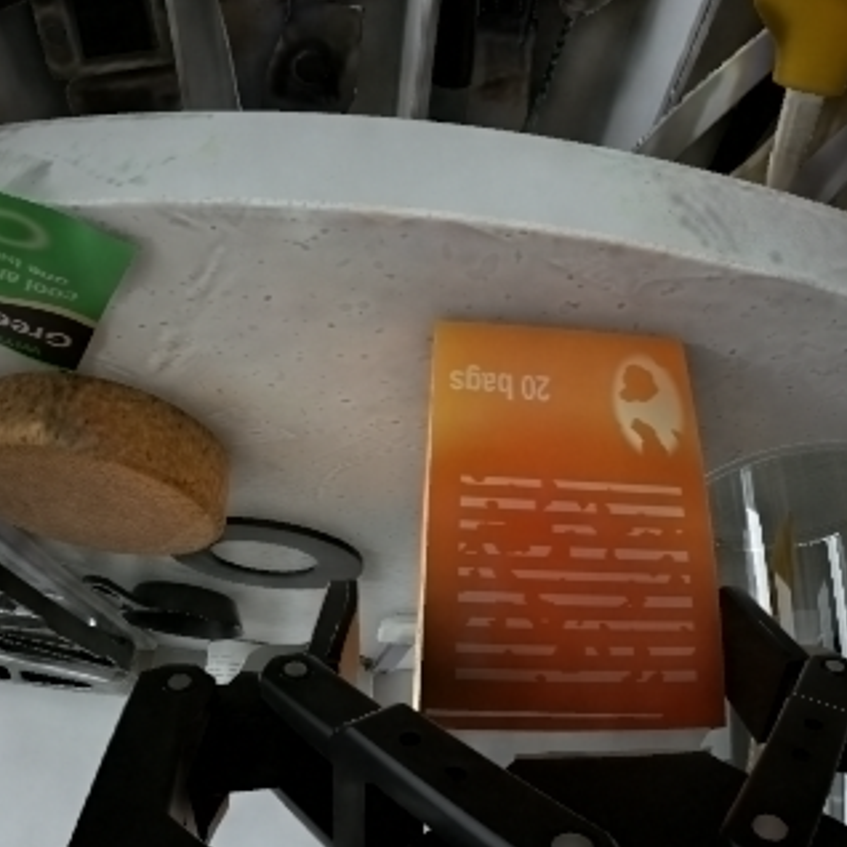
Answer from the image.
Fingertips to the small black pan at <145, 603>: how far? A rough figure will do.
About 0.33 m.
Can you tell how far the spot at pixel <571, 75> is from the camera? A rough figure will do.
About 0.25 m.
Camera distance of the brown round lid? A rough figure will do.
About 0.24 m.
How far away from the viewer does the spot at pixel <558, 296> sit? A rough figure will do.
About 0.17 m.
